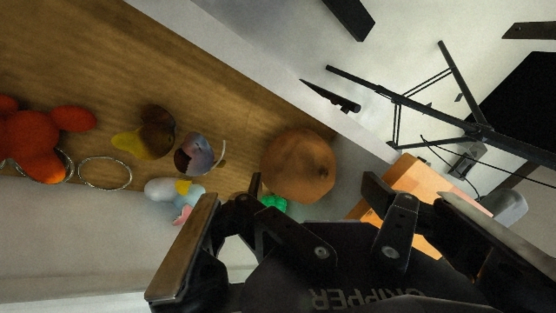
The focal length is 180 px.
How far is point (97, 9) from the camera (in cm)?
10.6
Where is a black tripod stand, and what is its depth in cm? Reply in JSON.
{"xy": [485, 129], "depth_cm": 51.2}
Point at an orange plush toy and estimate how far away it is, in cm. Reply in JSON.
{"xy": [21, 145], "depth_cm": 11.2}
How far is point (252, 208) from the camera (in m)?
0.100
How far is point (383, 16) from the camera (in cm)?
65.7
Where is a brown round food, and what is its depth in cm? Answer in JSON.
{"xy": [290, 158], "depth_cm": 16.3}
